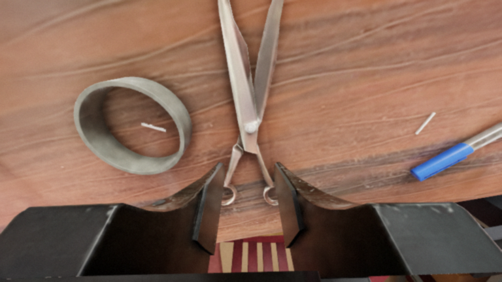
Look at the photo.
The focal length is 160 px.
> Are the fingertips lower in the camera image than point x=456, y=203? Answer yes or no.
No.
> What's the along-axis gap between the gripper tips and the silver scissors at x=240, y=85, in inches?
0.9
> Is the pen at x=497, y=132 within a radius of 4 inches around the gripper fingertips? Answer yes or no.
No.
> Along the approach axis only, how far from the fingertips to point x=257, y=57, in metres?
0.035
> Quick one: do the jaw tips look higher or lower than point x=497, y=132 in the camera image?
Lower.
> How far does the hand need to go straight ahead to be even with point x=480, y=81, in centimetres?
3.0
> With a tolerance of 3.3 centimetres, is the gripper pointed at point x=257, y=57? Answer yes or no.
No.
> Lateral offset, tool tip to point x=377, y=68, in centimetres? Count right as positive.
9.3
